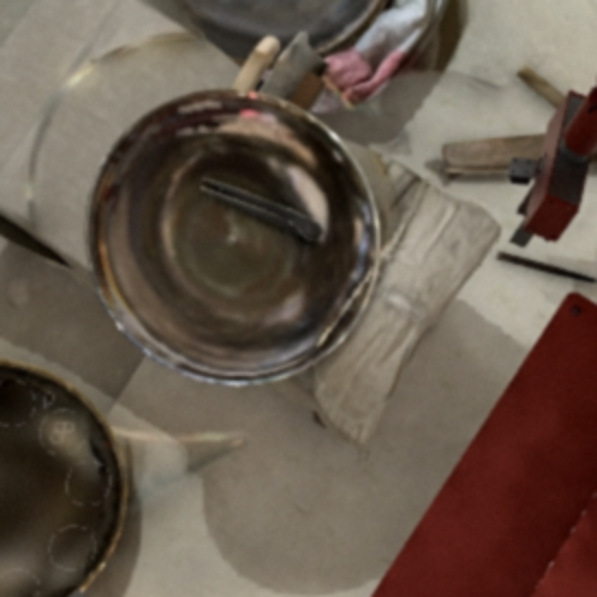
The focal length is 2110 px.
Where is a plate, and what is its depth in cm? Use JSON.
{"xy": [180, 241], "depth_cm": 230.8}
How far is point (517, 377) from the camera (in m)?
2.376
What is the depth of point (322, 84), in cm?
239.4
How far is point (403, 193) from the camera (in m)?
2.399
